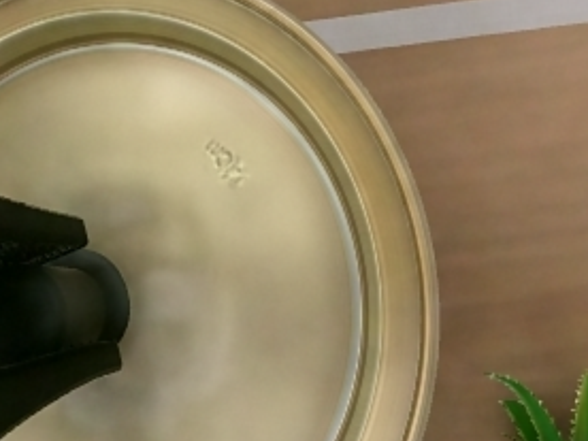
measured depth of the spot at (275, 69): 20 centimetres.
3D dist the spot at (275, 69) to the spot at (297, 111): 1 centimetre.
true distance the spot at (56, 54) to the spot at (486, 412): 16 centimetres.
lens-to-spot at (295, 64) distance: 19 centimetres.
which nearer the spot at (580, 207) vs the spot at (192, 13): The spot at (192, 13).
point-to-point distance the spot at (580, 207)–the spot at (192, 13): 13 centimetres.
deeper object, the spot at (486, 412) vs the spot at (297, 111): The spot at (486, 412).
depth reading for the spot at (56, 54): 22 centimetres.
